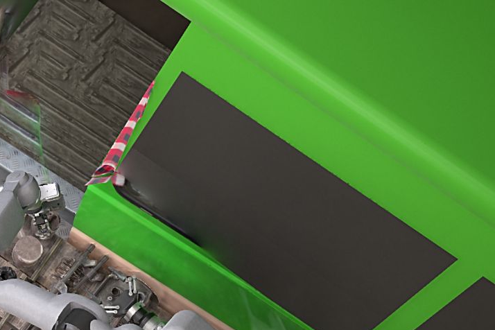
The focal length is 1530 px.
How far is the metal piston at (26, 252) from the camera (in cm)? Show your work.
Real span ≈ 9.3 cm
Edges: (18, 265), (36, 238)
Span in the image = √((36 − 18)² + (265 − 238)²) = 32 px
Distance = focal length × real span ÷ span in the image = 1530 × 9.3 ÷ 32 = 444.7 cm
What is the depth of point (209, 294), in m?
4.235
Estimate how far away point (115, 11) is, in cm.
488.0
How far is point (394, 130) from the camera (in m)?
3.337
